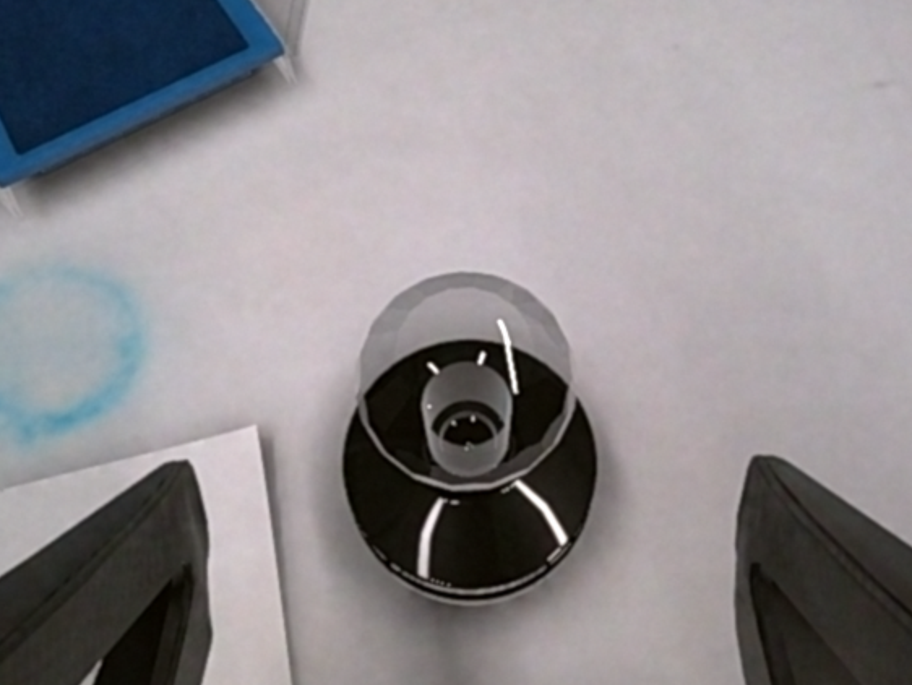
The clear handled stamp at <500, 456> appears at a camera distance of 4 inches.
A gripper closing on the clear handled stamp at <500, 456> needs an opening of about 2 inches.
